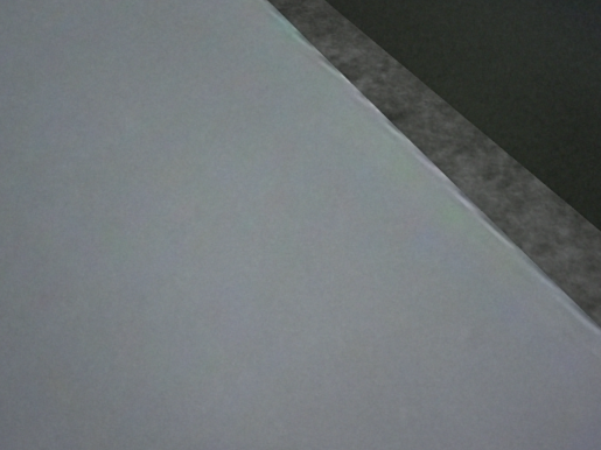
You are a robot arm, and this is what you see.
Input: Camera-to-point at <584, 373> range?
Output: 27.7 cm
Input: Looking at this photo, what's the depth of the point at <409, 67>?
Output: 150.2 cm
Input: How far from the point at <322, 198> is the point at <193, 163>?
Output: 6.8 cm
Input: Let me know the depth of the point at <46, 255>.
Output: 31.7 cm
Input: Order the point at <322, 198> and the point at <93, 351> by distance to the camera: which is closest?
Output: the point at <93, 351>
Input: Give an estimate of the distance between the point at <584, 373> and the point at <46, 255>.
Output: 23.6 cm
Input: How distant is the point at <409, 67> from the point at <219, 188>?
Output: 123.9 cm
